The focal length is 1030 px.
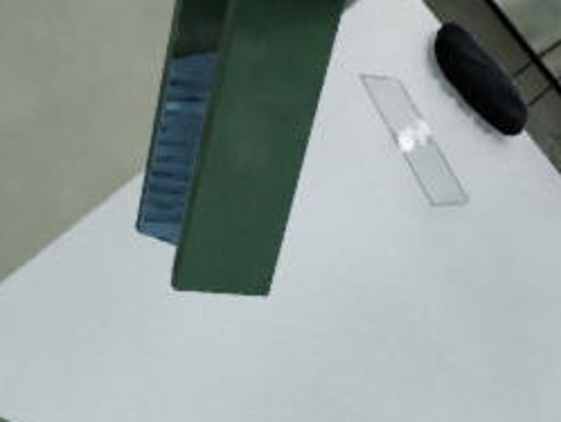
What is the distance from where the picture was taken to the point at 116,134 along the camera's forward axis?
1678mm

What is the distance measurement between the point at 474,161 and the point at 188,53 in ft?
1.806

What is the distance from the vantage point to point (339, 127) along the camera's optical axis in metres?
0.670

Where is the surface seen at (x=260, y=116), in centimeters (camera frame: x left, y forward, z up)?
(0.5, 22.8, 2.1)

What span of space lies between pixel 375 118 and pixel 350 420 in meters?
0.245

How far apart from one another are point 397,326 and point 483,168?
22.2 centimetres

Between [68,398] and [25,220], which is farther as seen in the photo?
[25,220]

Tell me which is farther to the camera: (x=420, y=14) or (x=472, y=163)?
(x=420, y=14)

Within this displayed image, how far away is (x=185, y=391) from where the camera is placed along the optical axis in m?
0.465

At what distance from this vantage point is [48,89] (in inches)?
63.63

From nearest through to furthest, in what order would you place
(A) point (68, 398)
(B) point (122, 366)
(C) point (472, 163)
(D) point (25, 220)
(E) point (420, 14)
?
1. (A) point (68, 398)
2. (B) point (122, 366)
3. (C) point (472, 163)
4. (E) point (420, 14)
5. (D) point (25, 220)

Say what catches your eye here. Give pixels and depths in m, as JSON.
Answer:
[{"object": "black pouch", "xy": [478, 89], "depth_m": 0.803}, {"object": "clear plastic panel", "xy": [390, 98], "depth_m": 0.732}]

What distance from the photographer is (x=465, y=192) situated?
74.7 centimetres

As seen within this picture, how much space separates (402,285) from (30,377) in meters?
0.282

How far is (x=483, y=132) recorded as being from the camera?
81.8cm

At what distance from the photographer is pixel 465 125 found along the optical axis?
31.58 inches

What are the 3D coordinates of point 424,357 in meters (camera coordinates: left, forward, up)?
(-0.083, 0.610, -0.085)

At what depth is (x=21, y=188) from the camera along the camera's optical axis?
4.842ft
